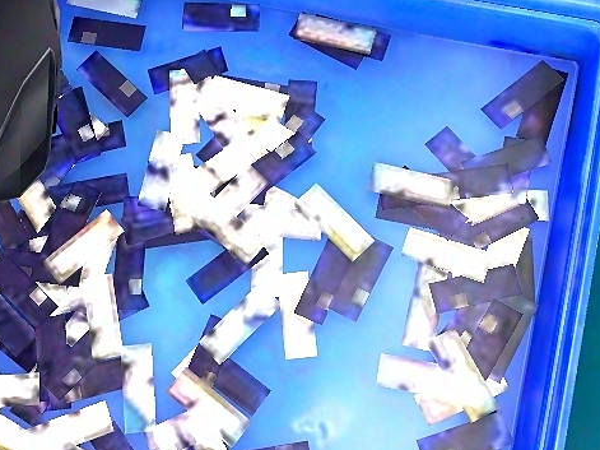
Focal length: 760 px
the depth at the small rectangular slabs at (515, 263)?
Roughly 29.7 centimeters.

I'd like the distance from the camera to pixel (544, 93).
Around 31.2 centimeters.

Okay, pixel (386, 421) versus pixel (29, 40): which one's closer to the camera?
Pixel (29, 40) is nearer the lens.

